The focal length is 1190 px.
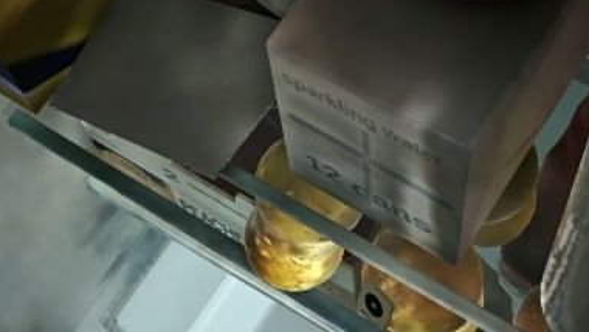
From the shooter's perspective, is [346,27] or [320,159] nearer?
[346,27]

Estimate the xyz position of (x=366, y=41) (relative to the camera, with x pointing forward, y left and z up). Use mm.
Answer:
(420, -25, 44)

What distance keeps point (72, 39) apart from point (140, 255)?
1.817ft

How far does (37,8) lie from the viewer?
19.94 inches

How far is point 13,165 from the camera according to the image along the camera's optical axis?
812mm

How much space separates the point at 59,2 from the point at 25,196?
35.6 centimetres

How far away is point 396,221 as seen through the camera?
497mm

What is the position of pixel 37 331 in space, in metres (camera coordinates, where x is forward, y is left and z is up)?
(0.995, 0.217, -0.140)

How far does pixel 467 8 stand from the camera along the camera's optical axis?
0.422 metres

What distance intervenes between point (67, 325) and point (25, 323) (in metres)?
0.074

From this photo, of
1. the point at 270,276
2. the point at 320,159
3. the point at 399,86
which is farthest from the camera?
the point at 270,276

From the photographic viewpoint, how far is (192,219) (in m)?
0.703

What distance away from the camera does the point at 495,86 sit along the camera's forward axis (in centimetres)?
40.8

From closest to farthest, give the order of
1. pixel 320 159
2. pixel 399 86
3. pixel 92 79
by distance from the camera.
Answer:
pixel 399 86 → pixel 320 159 → pixel 92 79

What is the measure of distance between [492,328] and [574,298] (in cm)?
6.0

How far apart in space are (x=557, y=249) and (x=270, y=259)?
0.749ft

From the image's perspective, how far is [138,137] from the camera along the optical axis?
0.527 meters

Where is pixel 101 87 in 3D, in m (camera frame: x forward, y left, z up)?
(0.541, 0.089, 0.036)

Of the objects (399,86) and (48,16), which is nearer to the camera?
(399,86)

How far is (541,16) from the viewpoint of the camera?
0.418 m

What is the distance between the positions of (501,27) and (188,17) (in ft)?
0.602

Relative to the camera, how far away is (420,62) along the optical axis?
41.4 cm

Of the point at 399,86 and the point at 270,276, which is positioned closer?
the point at 399,86
